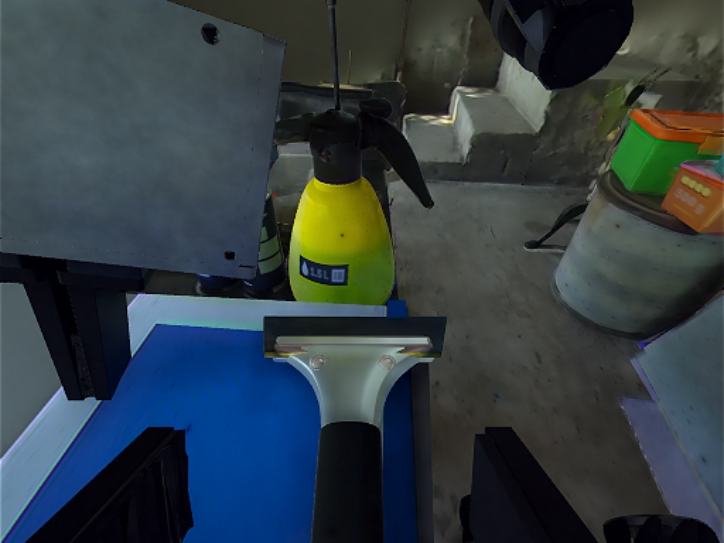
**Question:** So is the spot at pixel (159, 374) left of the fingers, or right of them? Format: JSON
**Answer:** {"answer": "left"}

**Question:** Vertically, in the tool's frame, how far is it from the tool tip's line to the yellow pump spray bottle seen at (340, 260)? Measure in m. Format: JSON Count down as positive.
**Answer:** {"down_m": -0.02}

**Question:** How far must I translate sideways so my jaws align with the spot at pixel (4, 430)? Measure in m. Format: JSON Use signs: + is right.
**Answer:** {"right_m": -0.18}

